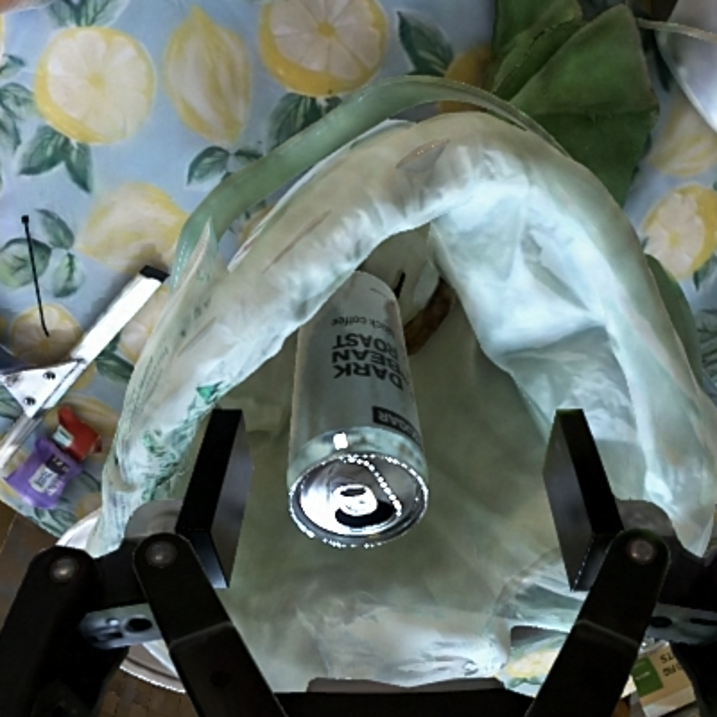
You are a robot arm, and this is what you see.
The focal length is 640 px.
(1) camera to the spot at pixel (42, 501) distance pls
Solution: 543 millimetres
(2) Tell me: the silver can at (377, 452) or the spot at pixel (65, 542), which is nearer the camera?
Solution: The silver can at (377, 452)
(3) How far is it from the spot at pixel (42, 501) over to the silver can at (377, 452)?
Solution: 444 millimetres
